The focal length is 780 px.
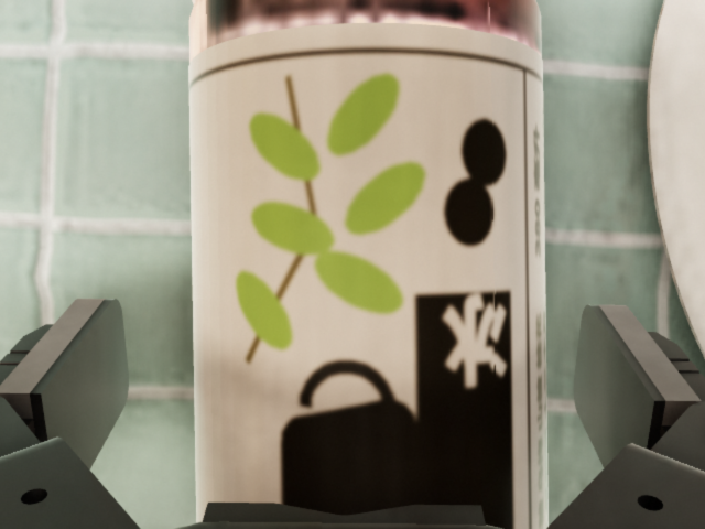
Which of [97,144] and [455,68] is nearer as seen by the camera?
[455,68]

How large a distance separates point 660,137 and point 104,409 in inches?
4.87

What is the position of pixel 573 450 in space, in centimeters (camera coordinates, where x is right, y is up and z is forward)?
(5.0, -4.2, 17.6)

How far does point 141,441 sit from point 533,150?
0.357 ft

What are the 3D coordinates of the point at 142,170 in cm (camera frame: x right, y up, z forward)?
(-4.7, 2.1, 17.4)

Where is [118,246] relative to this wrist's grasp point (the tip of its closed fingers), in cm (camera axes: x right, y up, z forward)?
(-5.2, 1.8, 2.2)

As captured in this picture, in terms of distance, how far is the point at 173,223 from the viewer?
0.175 m

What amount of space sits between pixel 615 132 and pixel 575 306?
0.132ft

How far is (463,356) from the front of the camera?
0.376ft

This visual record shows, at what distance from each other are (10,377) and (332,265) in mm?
49

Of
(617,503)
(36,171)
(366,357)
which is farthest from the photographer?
(36,171)

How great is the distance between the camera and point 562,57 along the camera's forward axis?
0.175 m

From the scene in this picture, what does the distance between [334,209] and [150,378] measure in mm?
84

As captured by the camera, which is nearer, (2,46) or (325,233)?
(325,233)

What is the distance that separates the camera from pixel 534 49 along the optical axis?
0.420 feet

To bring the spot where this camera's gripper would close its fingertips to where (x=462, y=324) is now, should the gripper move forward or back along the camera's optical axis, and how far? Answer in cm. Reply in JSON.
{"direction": "back", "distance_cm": 3.8}

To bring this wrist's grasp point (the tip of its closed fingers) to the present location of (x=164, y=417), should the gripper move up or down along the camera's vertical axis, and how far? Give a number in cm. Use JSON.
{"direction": "down", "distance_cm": 2.1}

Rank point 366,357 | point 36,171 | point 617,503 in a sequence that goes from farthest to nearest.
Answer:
1. point 36,171
2. point 366,357
3. point 617,503

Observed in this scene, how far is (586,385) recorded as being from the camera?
0.141 m

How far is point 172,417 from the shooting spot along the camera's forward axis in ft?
0.578

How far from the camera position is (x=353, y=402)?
112 mm

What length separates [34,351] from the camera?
0.398 feet

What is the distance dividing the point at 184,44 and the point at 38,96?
0.112 ft

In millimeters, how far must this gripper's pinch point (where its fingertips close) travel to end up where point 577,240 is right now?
59

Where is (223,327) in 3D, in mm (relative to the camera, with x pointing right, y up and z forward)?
(-20, -10, 122)

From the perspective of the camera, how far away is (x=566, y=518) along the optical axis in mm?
76

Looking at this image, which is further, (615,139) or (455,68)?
(615,139)
